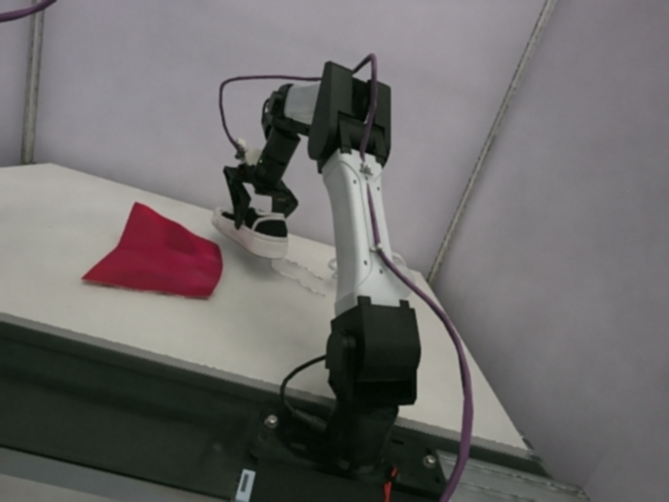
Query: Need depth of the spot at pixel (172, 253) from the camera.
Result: 70 centimetres.
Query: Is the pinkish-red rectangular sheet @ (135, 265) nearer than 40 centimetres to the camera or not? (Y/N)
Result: N.
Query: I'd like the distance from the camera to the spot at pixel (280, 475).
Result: 35 centimetres.
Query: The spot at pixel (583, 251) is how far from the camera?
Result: 59 centimetres.
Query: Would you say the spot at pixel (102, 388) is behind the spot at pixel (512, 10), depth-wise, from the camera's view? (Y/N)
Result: N.
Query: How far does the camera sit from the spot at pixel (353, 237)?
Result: 42 centimetres.
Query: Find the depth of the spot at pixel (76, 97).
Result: 104 centimetres.
